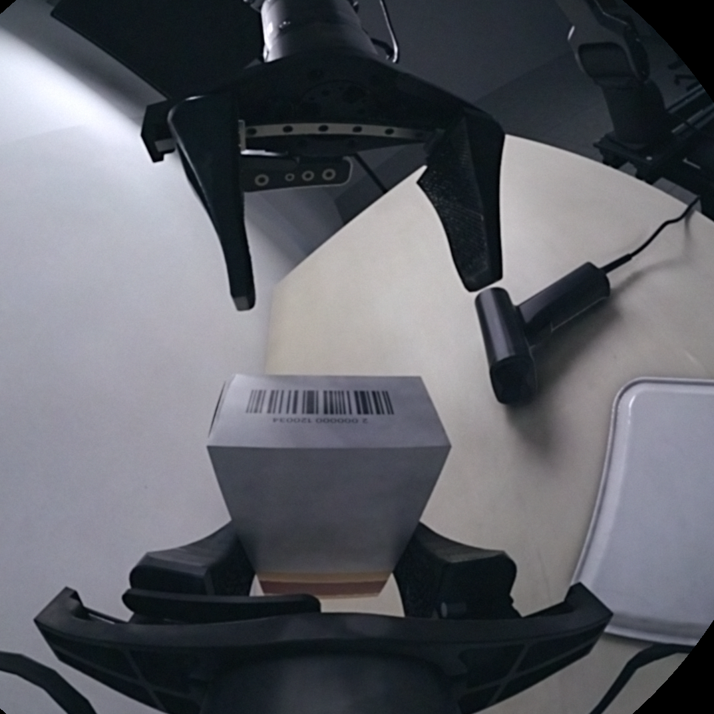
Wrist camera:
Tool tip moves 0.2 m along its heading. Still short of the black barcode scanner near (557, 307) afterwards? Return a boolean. false
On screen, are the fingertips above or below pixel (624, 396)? below
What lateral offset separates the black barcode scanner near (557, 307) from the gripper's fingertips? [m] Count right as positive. 0.212
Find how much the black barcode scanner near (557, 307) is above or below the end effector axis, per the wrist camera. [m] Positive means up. 0.121
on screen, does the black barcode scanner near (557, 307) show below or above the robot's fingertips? above
